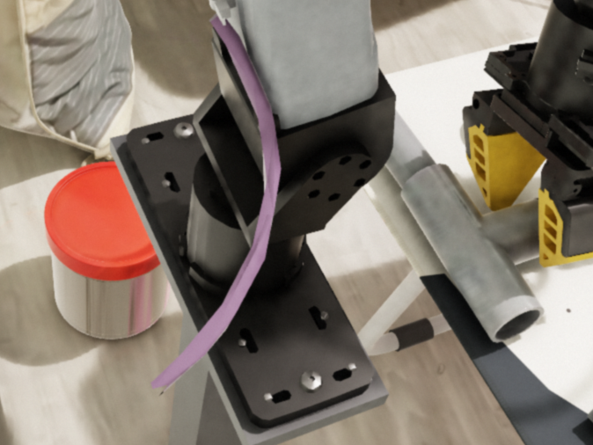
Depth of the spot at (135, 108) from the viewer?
102.4 centimetres

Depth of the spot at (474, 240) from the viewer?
55.4 centimetres

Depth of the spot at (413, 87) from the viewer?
66.5 centimetres

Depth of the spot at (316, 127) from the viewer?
43.3 centimetres

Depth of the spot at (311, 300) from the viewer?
54.1 centimetres

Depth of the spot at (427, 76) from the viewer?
67.4 centimetres

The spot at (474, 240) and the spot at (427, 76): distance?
16.1 centimetres

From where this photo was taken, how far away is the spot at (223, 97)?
49.9 centimetres

